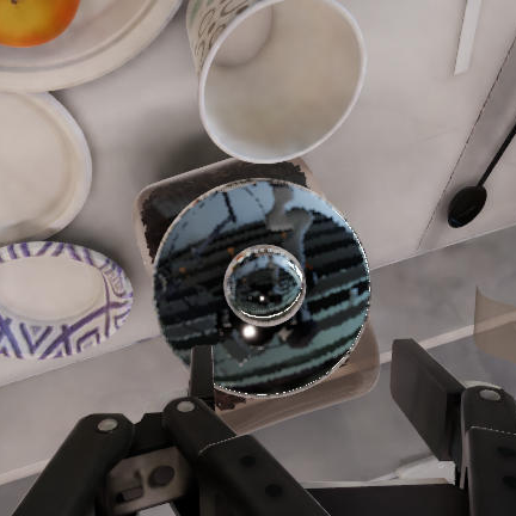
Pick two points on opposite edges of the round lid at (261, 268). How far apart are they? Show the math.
True size: about 12.6 cm
Endpoints: (261, 178), (261, 398)
Size in pixels = 398 - 178 = 220 px
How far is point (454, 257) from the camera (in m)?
0.533
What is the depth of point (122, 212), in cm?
40.6
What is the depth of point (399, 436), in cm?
42.7
